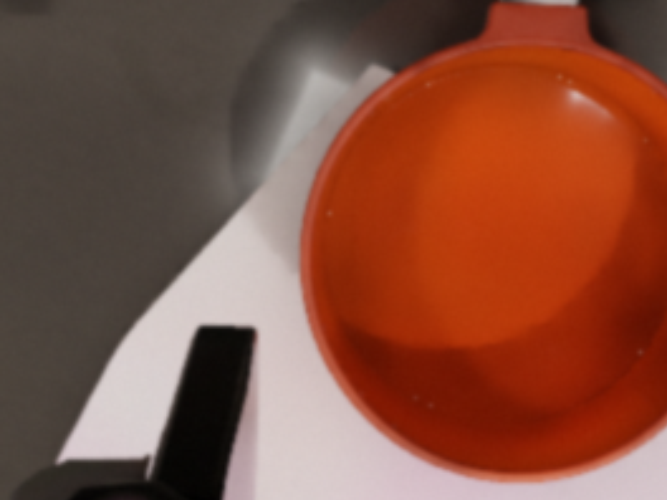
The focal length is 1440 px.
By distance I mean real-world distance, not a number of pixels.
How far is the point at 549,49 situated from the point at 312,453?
101 mm

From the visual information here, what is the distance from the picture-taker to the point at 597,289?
265 mm

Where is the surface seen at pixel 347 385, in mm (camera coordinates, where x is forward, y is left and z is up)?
(235, -2, -22)

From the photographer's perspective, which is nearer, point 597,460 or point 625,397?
point 597,460

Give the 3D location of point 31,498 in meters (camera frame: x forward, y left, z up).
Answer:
(0.125, 0.026, -0.021)

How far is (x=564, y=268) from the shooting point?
26.5 centimetres

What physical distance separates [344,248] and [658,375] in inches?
2.38

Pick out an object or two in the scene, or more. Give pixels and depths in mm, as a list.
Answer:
- red measuring cup (546, 220): 264 mm

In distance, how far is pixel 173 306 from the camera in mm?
281

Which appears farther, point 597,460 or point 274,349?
point 274,349

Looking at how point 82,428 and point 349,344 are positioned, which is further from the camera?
point 82,428

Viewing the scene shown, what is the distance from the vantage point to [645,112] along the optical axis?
0.820 ft

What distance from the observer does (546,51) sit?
237 millimetres

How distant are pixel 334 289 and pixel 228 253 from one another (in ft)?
0.08

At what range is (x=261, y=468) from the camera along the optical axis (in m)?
0.29

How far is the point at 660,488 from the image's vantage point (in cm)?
29.1

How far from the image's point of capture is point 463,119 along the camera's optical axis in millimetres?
262
